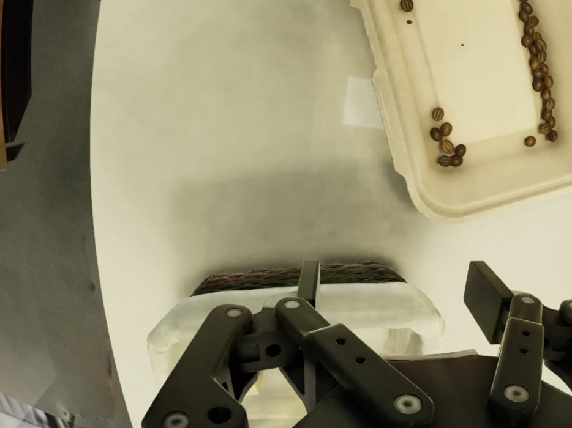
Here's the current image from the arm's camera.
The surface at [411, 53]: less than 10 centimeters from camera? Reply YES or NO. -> NO
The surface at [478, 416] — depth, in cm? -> 6.8 centimeters
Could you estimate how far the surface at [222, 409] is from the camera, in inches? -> 3.0 inches
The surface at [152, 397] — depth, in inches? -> 13.7 inches
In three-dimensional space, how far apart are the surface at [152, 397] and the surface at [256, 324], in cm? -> 31.1 centimeters
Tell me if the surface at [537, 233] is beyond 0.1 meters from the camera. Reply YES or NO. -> YES
